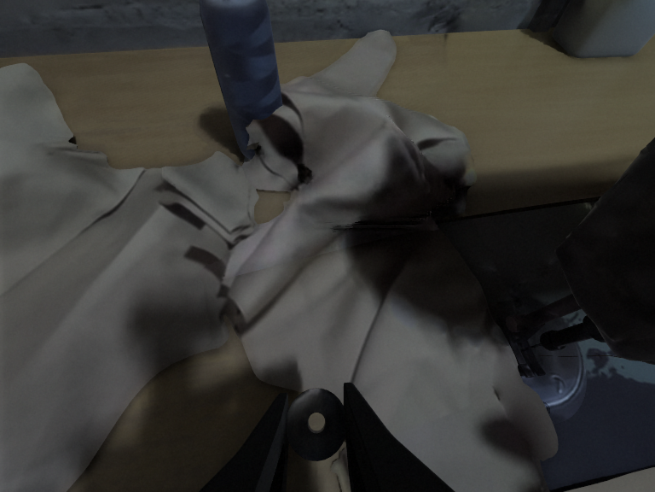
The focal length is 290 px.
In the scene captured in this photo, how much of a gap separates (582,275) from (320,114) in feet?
0.550

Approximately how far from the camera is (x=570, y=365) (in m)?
0.168

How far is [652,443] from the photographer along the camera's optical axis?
0.492ft

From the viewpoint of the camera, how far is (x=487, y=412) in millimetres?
151

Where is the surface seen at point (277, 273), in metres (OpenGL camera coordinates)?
(-0.032, -0.018, -0.185)

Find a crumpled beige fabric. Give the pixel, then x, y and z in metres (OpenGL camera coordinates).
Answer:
(440, 352), at (0.065, -0.061, -0.165)

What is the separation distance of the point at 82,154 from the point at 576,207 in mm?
384

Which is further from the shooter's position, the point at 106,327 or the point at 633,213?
the point at 106,327

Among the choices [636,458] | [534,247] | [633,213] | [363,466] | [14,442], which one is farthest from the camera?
[534,247]

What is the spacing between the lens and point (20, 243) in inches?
6.25

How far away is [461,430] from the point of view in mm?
147

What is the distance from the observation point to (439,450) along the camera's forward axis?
143 mm

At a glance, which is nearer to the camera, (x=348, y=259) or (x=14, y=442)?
(x=14, y=442)

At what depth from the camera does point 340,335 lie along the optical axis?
169 millimetres

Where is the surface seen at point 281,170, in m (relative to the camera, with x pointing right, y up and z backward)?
(-0.035, 0.058, -0.220)

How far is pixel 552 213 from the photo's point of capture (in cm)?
22.3

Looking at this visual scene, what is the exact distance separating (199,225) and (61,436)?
0.126 metres

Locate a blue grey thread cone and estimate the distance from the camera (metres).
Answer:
[244, 23], 0.152 metres

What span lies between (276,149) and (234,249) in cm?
7.8
